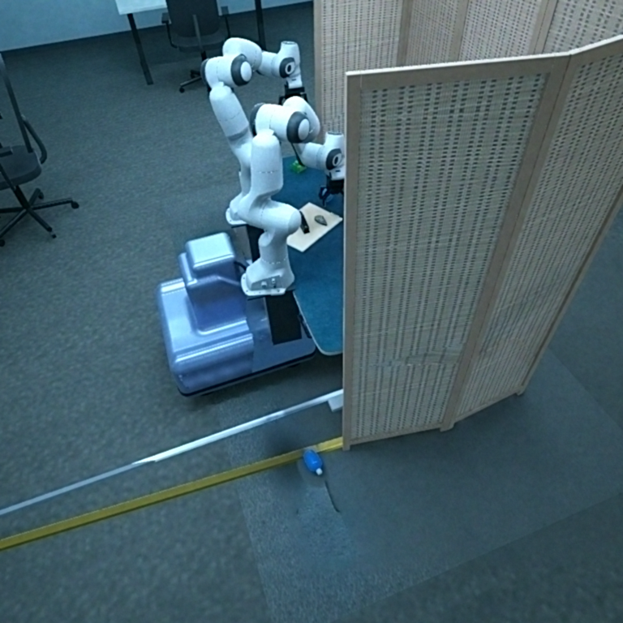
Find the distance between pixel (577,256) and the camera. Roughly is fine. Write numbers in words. one hundred seventy centimetres
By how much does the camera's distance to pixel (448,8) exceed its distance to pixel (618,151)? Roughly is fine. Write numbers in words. sixty-seven centimetres
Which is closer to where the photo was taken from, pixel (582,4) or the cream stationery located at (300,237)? pixel (582,4)
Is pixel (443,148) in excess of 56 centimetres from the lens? yep
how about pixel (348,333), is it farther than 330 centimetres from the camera nope
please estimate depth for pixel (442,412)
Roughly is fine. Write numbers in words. two hundred seventeen centimetres
